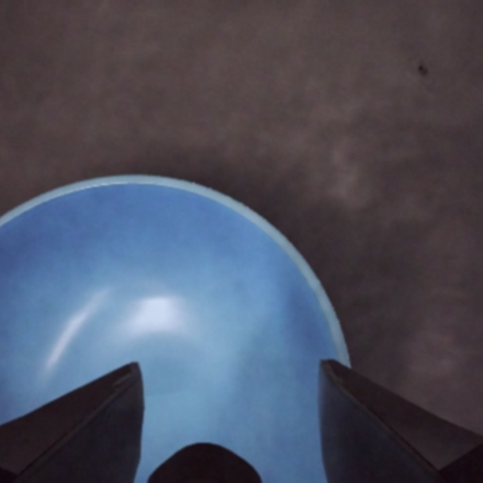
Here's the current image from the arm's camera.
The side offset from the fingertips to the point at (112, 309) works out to 4.4 centimeters left.
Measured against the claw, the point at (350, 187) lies right.
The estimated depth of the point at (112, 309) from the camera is 23.6 centimeters.
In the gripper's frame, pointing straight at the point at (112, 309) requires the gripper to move down.
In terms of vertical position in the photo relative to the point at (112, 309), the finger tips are further down.
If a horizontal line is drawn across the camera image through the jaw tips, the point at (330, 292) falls above it.
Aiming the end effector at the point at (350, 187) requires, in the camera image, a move up.
